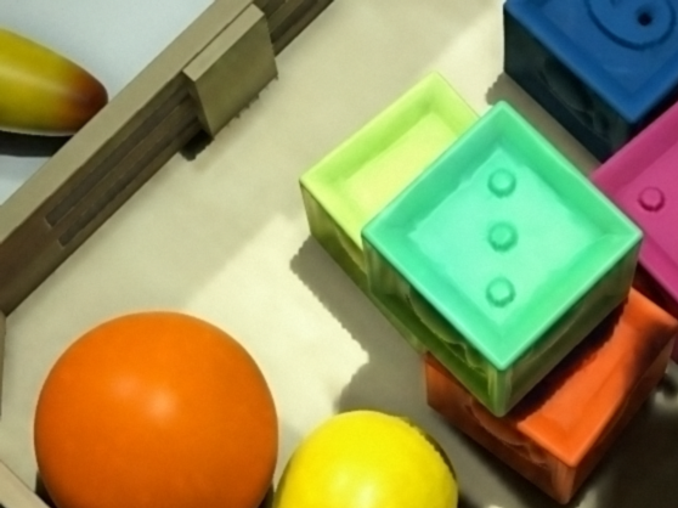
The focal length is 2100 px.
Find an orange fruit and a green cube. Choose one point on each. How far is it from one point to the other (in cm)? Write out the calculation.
Orange fruit: at (145, 415), depth ≈ 57.5 cm
Green cube: at (507, 309), depth ≈ 54.7 cm
Offset in the image plane ≈ 10.2 cm
Depth offset = 57.5 − 54.7 = 2.8 cm
Total distance = √(offset in the image plane² + depth offset²) = √(10.2² + 2.8²) = 10.6 cm
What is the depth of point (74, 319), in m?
0.65
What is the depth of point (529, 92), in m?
0.67
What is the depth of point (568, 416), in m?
0.60
